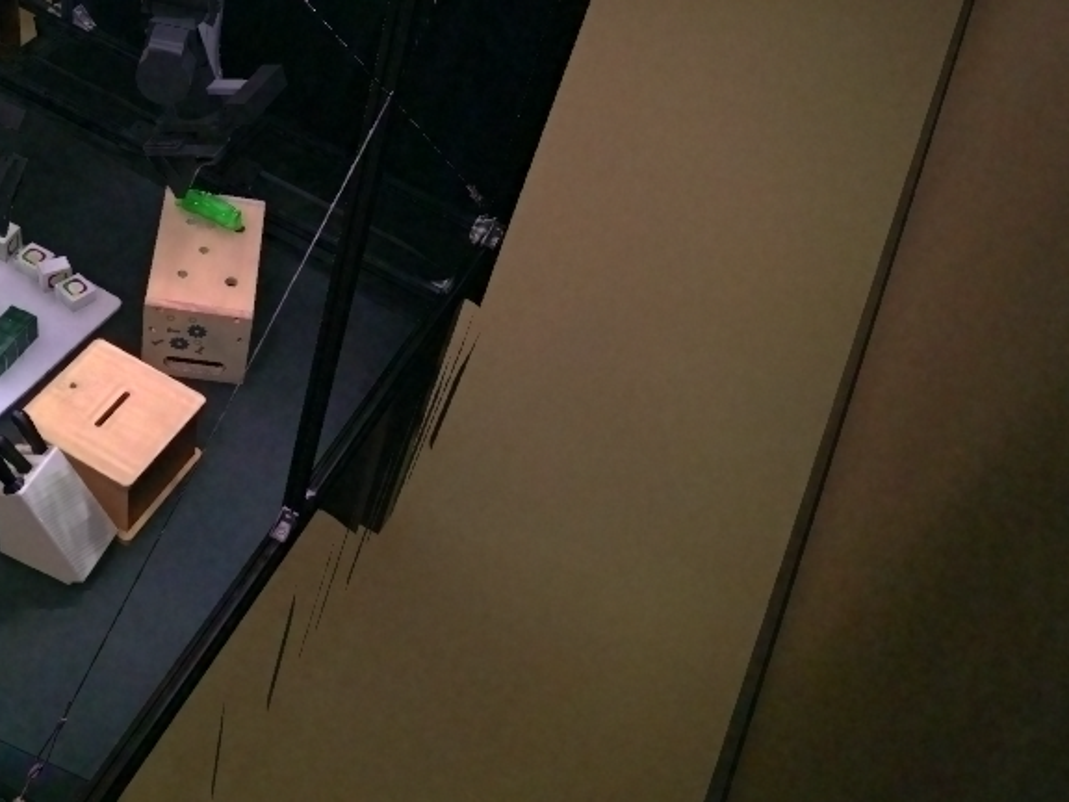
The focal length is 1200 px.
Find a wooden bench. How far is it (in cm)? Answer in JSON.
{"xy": [188, 249], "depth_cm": 147.3}
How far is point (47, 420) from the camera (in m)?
1.294
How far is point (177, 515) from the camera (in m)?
1.387
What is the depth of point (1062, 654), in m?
1.158
